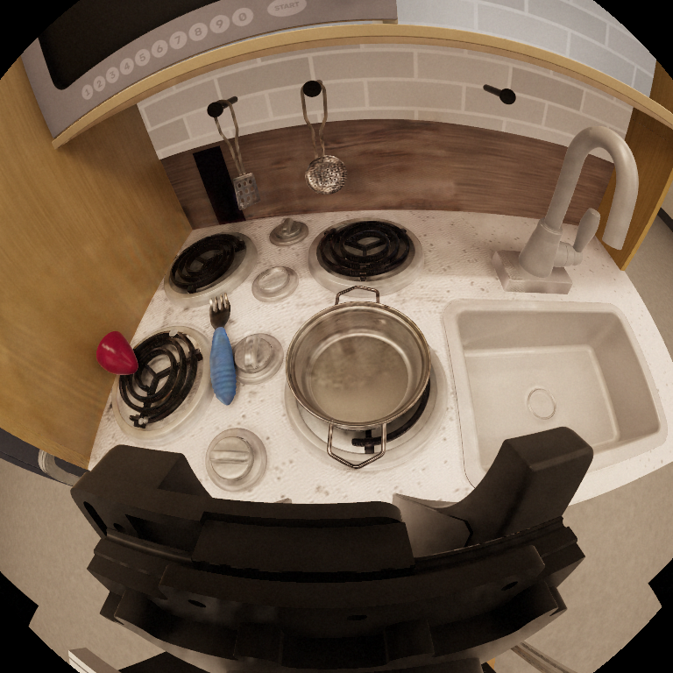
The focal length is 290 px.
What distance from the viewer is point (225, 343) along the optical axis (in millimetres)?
255

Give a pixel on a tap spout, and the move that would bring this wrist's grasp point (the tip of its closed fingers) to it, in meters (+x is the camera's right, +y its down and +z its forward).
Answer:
(590, 136), offset (0.196, -0.248, -0.014)

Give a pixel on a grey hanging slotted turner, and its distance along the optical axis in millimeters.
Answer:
[249, 203], 327 millimeters

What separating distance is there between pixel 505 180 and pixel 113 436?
56.7 centimetres

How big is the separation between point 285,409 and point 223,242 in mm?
248

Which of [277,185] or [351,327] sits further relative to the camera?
[277,185]

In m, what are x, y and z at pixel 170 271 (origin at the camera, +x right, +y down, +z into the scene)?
(-0.216, -0.085, 0.331)

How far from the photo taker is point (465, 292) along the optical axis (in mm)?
282

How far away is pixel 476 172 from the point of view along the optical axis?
0.32 m

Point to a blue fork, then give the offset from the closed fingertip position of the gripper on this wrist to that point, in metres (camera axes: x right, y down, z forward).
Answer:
[225, 386], offset (-0.098, -0.049, 0.093)

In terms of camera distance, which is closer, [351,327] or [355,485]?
[355,485]

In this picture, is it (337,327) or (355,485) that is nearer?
(355,485)

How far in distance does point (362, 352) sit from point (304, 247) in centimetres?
18.2

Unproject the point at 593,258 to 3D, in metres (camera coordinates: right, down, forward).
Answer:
(0.377, -0.115, 0.299)

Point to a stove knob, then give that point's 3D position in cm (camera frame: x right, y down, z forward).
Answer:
(230,467), at (-8.0, 9.9, 19.4)

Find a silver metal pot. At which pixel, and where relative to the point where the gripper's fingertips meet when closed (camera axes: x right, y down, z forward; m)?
(343, 343), offset (0.003, -0.085, 0.096)

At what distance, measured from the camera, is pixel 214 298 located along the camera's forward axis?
0.31 m

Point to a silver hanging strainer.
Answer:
[334, 188]

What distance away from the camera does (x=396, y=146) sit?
30.3cm

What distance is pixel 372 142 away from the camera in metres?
0.30

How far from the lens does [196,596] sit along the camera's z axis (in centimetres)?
2.2

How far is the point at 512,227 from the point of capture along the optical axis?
343 millimetres

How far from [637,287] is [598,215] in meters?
1.64
